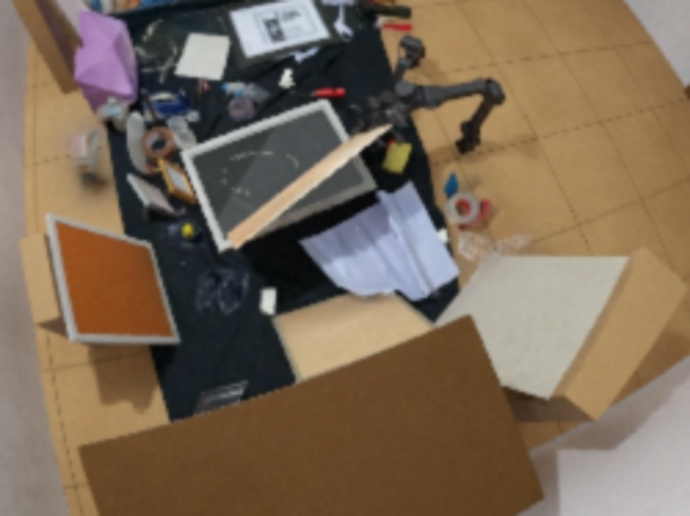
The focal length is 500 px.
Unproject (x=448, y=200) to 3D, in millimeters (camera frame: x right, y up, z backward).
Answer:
(394, 213, -1849)

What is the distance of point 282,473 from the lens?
834mm

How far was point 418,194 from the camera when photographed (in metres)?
1.873

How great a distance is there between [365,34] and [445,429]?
1.795 metres

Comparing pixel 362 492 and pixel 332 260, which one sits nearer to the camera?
pixel 362 492

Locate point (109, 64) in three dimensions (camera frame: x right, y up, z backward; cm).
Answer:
(-84.6, 68.0, -153.8)

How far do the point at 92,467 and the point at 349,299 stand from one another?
1016 millimetres

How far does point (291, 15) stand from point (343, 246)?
1149 millimetres

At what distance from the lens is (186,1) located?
79.58 inches

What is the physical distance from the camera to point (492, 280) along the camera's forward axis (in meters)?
1.692

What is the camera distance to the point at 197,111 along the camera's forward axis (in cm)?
183.6

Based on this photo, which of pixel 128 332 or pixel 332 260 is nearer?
pixel 128 332

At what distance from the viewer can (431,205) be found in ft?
6.122

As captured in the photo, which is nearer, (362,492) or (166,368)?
(362,492)

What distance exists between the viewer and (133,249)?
156.3 cm

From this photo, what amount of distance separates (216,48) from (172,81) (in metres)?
0.253

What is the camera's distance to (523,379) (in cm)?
124.1
